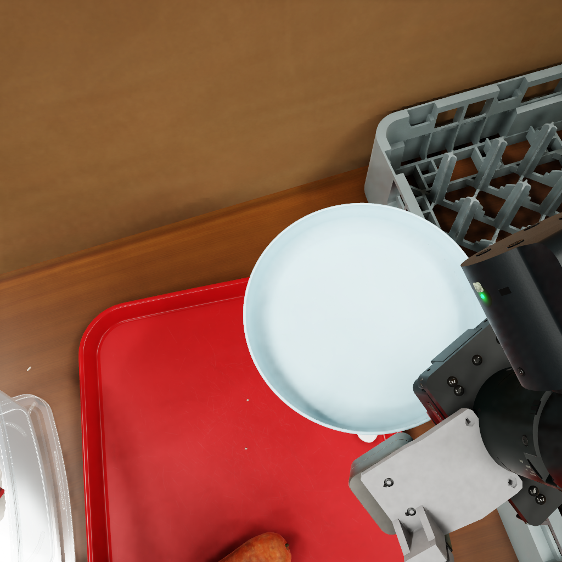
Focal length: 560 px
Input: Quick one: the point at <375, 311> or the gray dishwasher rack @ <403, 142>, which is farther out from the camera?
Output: The gray dishwasher rack @ <403, 142>
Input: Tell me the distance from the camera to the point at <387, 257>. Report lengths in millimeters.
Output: Roughly 464 millimetres
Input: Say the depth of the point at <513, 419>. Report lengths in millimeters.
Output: Roughly 272 millimetres
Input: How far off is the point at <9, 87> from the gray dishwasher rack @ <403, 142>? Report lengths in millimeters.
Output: Roughly 377 millimetres
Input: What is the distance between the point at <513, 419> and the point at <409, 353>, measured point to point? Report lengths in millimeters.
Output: Roughly 162 millimetres
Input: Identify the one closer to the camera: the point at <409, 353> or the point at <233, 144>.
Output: The point at <409, 353>
